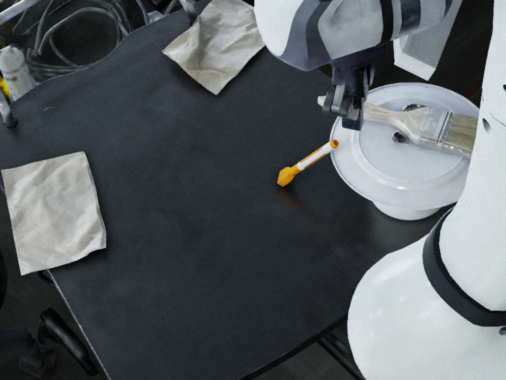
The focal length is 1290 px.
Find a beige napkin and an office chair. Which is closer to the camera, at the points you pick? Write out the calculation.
Beige napkin: at (64, 203), depth: about 155.5 cm
Office chair: at (22, 339), depth: about 213.5 cm
Compare the depths: 155.5 < 213.5
Answer: beige napkin
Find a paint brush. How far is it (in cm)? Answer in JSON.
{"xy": [446, 127], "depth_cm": 146.1}
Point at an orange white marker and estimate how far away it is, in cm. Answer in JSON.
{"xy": [314, 156], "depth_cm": 148.9}
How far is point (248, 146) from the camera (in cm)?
159.9
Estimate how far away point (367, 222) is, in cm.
151.6
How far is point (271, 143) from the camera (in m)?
1.599
